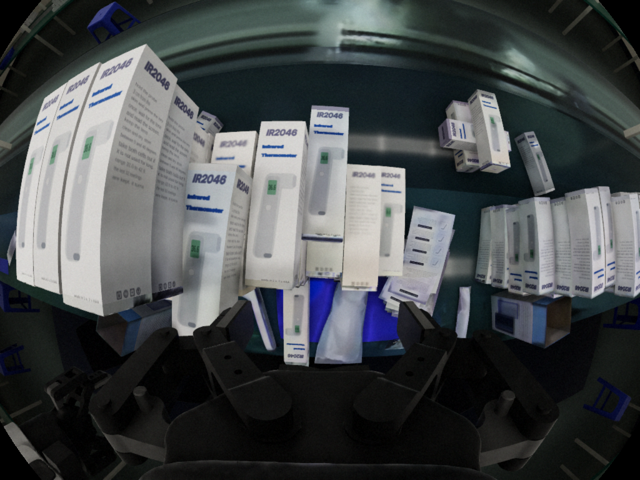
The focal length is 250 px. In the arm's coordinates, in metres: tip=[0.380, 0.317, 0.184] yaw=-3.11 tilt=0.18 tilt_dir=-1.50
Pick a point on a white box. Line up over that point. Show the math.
White box: at (271, 178)
Going straight down, the gripper lands at: (327, 274)
Error right in the picture ~ -0.054 m
Error up in the picture ~ 0.107 m
Picture right, in the arm's axes = (cos(yaw), sin(yaw)) = (cos(-3.11), sin(-3.11)) = (-1.000, -0.032)
Picture up, in the arm's axes = (-sin(yaw), cos(yaw)) = (0.032, -1.000)
Move = error right * picture right + error up * picture up = -0.054 * (-1.000, -0.032) + 0.107 * (0.032, -1.000) = (0.057, -0.105) m
Target = tip + move = (0.380, 0.317) + (0.057, -0.105) = (0.437, 0.212) m
Distance to move = sqrt(0.057**2 + (-0.105)**2) = 0.119 m
Lined up before moving (within 0.02 m)? 0.119 >= 0.02, so no
